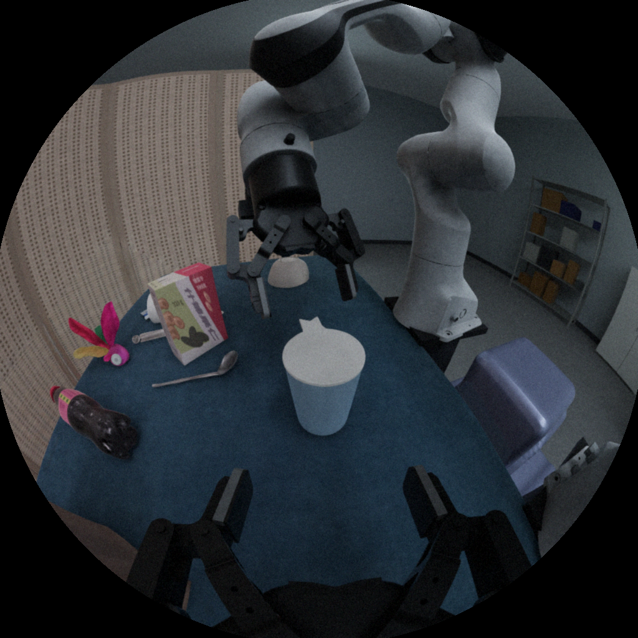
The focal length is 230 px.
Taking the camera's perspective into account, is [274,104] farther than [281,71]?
Yes

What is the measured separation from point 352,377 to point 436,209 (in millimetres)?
317

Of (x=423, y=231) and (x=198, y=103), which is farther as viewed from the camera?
(x=198, y=103)

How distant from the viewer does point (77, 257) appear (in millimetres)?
514

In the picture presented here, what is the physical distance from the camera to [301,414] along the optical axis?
0.233m

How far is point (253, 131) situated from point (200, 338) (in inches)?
12.83

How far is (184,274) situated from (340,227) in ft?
0.807

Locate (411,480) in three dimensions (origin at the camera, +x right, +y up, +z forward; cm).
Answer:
(4.8, -8.4, 8.9)

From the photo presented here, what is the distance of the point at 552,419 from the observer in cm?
18.9

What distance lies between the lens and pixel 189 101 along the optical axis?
55.3 cm

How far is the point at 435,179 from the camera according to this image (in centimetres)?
30.3

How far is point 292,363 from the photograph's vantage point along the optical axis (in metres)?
0.201

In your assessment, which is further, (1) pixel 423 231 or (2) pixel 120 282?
(2) pixel 120 282

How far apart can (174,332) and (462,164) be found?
0.506 meters

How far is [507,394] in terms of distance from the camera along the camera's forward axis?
0.858 feet

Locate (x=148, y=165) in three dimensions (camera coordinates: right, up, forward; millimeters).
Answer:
(-747, 674, 619)

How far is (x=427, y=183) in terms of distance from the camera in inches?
12.44
